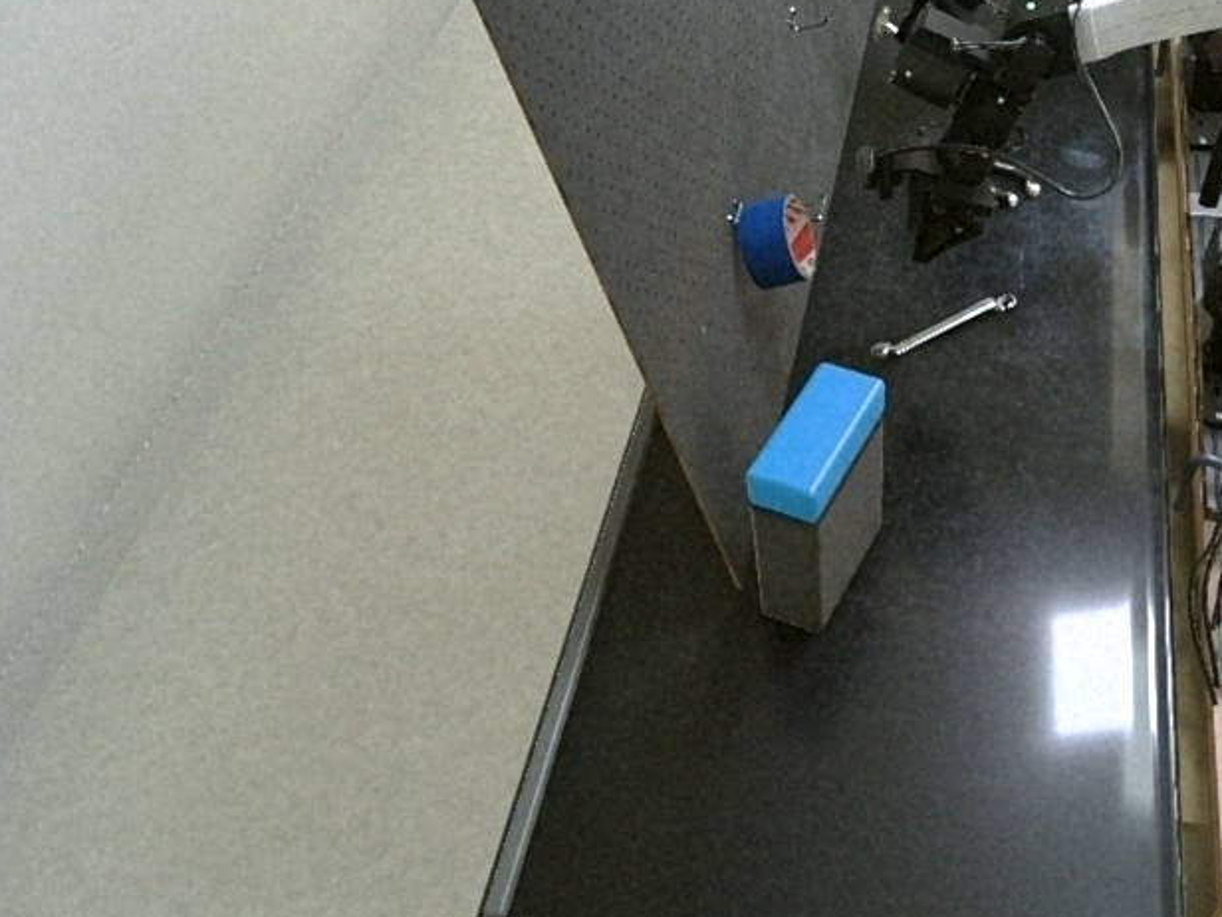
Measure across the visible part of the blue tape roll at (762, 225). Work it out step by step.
Real size ~ 8.3 cm
Edge pixels: (766, 200), (788, 285)
Size in pixels = sqrt((788 - 766)**2 + (285 - 200)**2) = 88 px
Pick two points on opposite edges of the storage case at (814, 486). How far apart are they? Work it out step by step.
Real size ~ 23.9 cm
Edge pixels: (811, 631), (818, 367)
Size in pixels = sqrt((818 - 811)**2 + (631 - 367)**2) = 264 px
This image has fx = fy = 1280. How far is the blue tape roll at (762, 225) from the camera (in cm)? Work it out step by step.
Depth = focal length * real size / size in pixels = 1280 * 8.3 / 88 = 120.7 cm
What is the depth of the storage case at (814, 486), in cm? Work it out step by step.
Depth = focal length * real size / size in pixels = 1280 * 23.9 / 264 = 115.9 cm
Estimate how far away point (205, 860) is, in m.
1.91
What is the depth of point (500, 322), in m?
2.63
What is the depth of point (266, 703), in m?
2.08
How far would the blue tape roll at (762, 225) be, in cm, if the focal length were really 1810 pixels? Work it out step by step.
Depth = focal length * real size / size in pixels = 1810 * 8.3 / 88 = 170.7 cm
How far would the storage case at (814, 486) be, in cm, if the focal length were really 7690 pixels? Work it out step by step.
Depth = focal length * real size / size in pixels = 7690 * 23.9 / 264 = 696.2 cm
